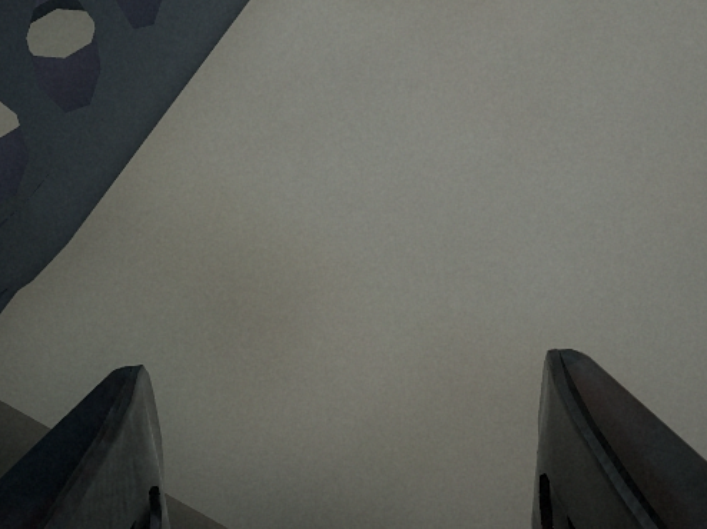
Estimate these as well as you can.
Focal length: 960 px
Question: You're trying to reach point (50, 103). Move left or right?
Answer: Left.

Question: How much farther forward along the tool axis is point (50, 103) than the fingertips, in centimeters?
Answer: 4.2 cm.

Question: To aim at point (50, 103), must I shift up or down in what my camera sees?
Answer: Up.

